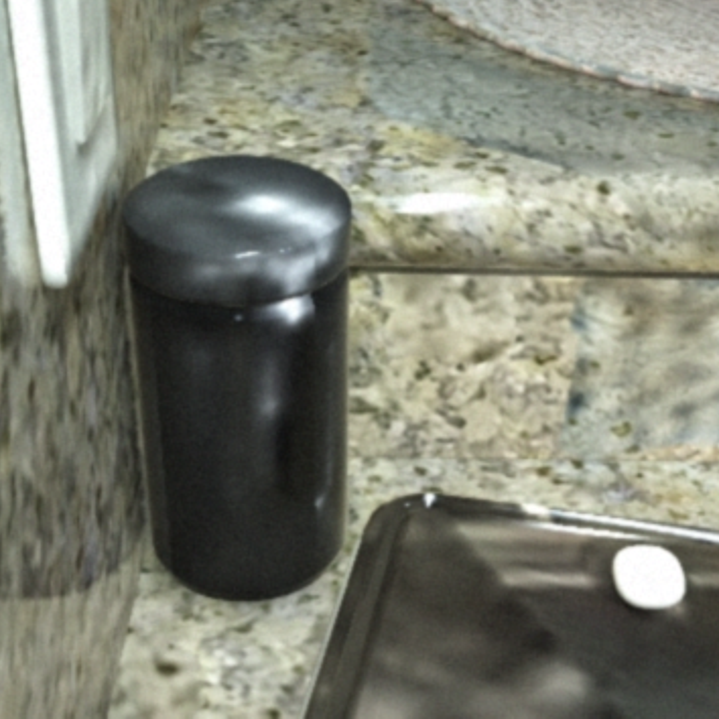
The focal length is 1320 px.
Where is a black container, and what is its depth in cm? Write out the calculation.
Pixel: (238, 435)
Edge pixels: (235, 154), (235, 600)
Span in pixels = 600 - 154 = 446 px
Real span ≈ 14.1 cm
Depth = focal length * real span / span in pixels = 1320 * 14.1 / 446 = 41.7 cm
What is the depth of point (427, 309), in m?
0.463
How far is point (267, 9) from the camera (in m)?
0.580
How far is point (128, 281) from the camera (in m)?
0.387
